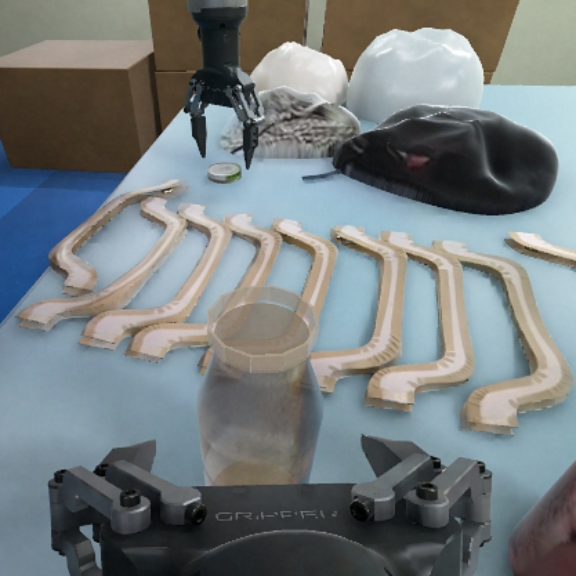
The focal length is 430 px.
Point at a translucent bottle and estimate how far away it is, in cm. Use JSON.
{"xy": [261, 427], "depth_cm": 18.8}
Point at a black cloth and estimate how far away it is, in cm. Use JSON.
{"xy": [467, 174], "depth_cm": 57.2}
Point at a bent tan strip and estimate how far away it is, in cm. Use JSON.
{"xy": [390, 351], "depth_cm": 37.5}
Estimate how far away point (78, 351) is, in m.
0.40
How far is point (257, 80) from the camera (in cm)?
95.5
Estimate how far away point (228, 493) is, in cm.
13.1
